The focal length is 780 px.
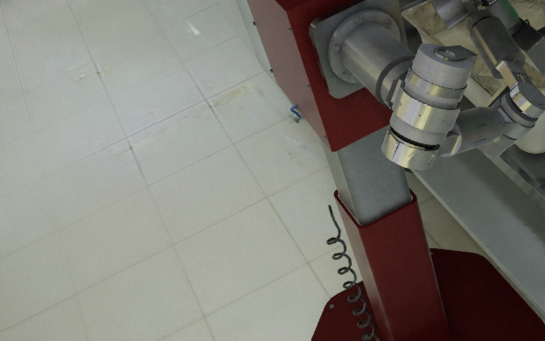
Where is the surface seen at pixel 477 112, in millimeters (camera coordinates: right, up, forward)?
(308, 88, 1162)

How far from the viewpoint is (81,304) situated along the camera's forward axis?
287.0cm

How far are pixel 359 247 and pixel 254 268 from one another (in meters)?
1.14

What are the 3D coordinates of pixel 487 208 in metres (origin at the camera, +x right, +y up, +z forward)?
(0.671, -0.119, 2.410)

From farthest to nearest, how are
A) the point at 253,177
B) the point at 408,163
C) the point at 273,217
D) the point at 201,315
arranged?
the point at 253,177 → the point at 273,217 → the point at 201,315 → the point at 408,163

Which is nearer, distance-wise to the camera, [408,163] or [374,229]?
[408,163]

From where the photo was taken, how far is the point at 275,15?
123.0 cm

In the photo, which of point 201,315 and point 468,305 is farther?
point 201,315

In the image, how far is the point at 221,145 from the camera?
130.54 inches

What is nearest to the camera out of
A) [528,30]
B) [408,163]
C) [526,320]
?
[408,163]

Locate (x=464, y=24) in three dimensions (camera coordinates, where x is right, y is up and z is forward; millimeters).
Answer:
(480, 365, 1927)

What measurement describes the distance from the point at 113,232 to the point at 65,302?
1.139ft

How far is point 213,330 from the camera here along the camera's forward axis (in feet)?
8.53

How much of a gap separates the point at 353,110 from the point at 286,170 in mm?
1791

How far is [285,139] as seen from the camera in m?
3.22

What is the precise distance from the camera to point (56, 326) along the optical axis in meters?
2.83

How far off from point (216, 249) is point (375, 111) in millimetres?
1653

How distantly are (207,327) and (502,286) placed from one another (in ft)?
3.43

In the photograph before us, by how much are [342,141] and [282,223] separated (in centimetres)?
157.0

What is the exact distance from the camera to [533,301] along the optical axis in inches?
84.08

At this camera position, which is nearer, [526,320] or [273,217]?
[526,320]

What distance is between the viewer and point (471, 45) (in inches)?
73.12

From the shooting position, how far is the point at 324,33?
1143 millimetres
